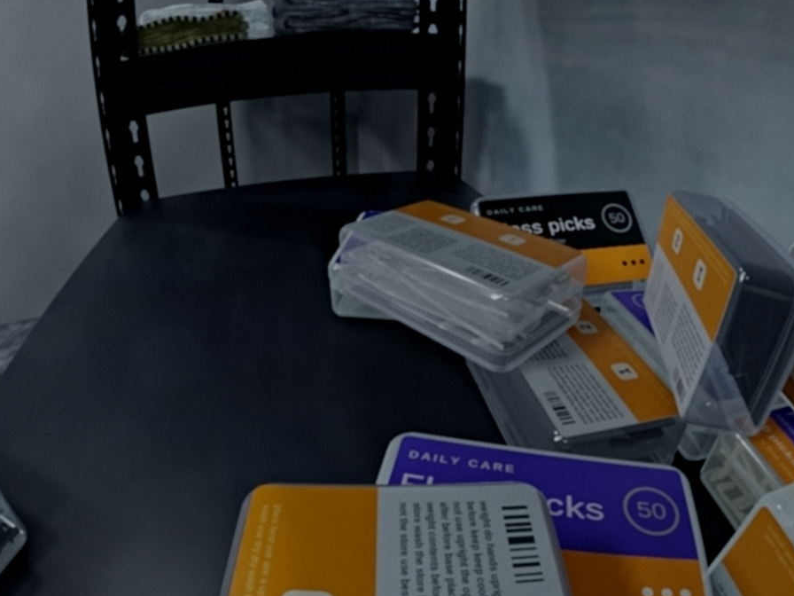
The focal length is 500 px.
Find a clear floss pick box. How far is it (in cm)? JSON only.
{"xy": [451, 270], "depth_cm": 15.9}
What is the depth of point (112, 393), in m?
0.199
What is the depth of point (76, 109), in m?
1.113
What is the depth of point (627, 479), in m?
0.122
